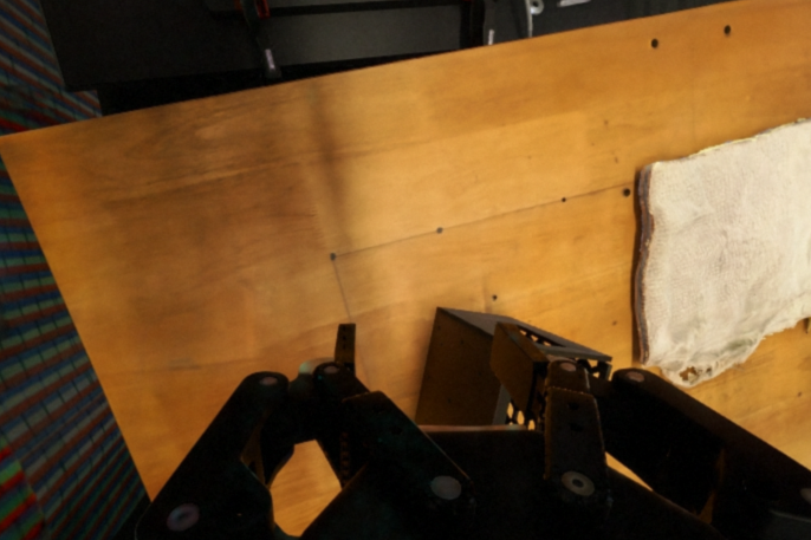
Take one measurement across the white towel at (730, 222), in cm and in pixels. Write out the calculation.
Physical span ~ 24.1 cm
Endpoints: (730, 140), (730, 367)
Apparent span = 367 - 140 = 227 px
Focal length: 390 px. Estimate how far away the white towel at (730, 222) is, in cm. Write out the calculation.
Depth = focal length * physical span / apparent span = 390 * 24.1 / 227 = 41.4 cm
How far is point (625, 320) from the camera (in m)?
0.418
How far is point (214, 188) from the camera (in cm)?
31.9
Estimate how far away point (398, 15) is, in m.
0.415
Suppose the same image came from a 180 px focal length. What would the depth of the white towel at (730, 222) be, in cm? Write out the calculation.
Depth = focal length * physical span / apparent span = 180 * 24.1 / 227 = 19.1 cm
